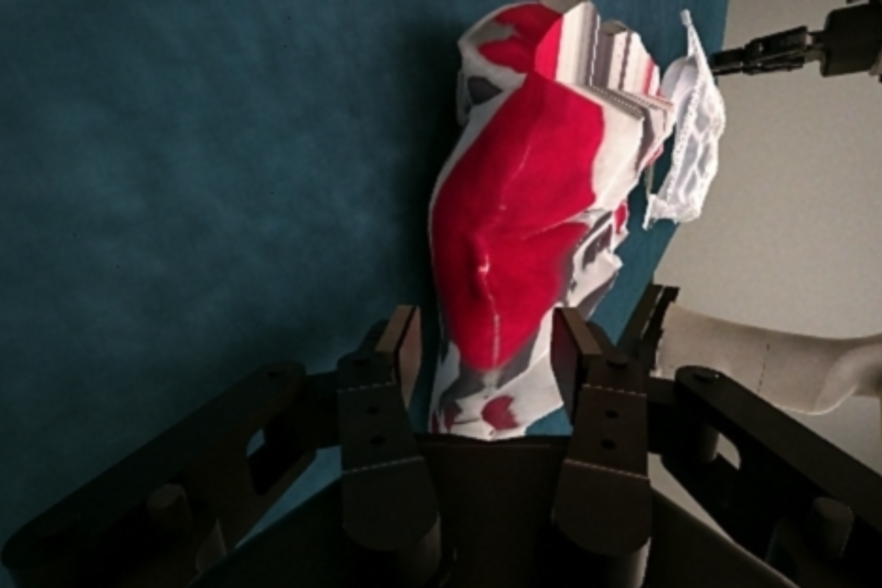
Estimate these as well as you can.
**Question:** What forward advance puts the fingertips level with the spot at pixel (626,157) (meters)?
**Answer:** Approximately 0.034 m

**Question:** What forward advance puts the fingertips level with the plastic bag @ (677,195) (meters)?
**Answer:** Approximately 0.371 m

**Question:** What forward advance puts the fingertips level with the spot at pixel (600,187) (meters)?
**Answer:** Approximately 0.035 m

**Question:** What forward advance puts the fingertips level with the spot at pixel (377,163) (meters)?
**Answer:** Approximately 0.032 m

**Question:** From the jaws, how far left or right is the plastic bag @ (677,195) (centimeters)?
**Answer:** Right 20.9 cm

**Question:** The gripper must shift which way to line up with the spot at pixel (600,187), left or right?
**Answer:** Right

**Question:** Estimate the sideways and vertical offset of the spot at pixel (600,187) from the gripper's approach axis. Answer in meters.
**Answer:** Right 0.042 m, then up 0.045 m

